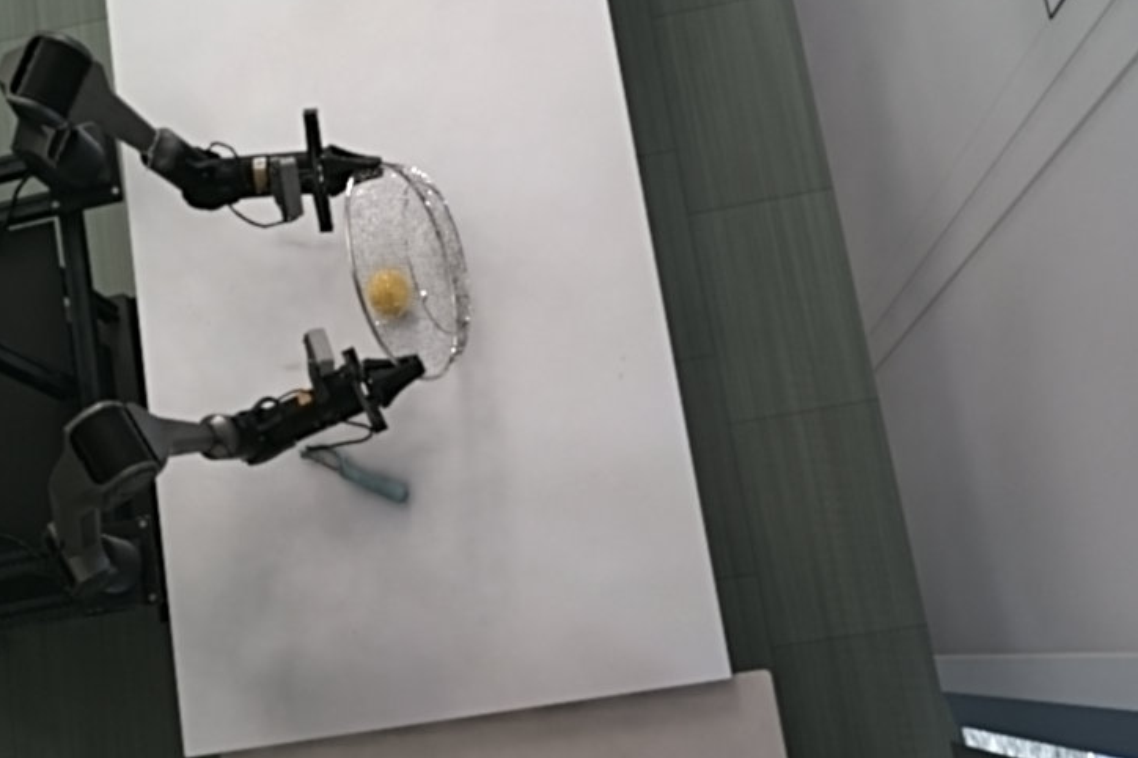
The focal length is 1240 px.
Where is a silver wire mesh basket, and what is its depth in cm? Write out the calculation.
Position in the image: (398, 167)
Opposite edges: (407, 166), (452, 366)
Span in the image = √((452 − 407)² + (366 − 166)²) = 205 px
Actual span ≈ 27.0 cm
Depth = focal length × actual span ÷ span in the image = 1240 × 27.0 ÷ 205 = 163.3 cm
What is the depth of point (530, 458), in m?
1.689
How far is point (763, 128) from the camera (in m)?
2.493
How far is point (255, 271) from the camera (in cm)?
178.8
